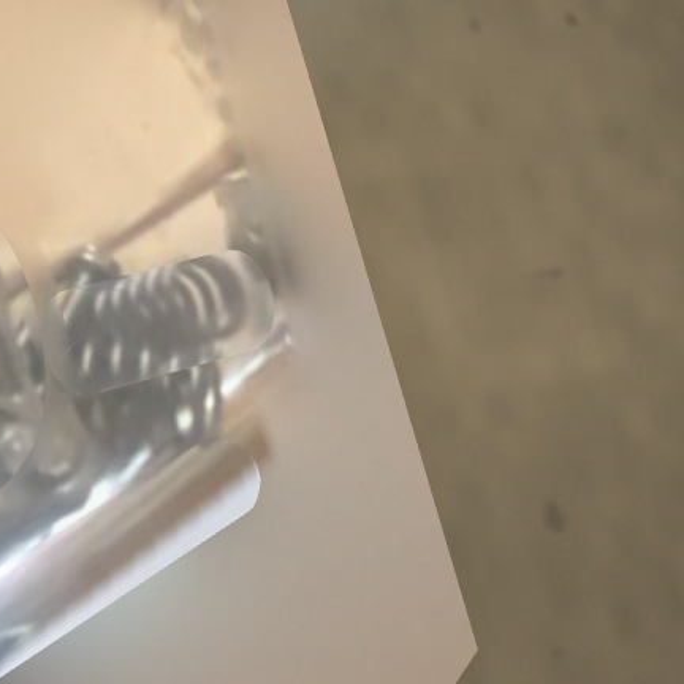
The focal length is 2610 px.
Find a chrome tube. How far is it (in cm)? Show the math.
Pixel: (81, 570)
Opposite edges: (22, 552), (71, 630)
Span in the image = √((71 − 22)² + (630 − 552)²) = 92 px
Physical span ≈ 1.9 cm
Distance = focal length × physical span / span in the image = 2610 × 1.9 / 92 = 53.9 cm
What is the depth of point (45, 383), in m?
0.58
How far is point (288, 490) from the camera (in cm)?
61.0
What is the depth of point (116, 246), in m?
0.60
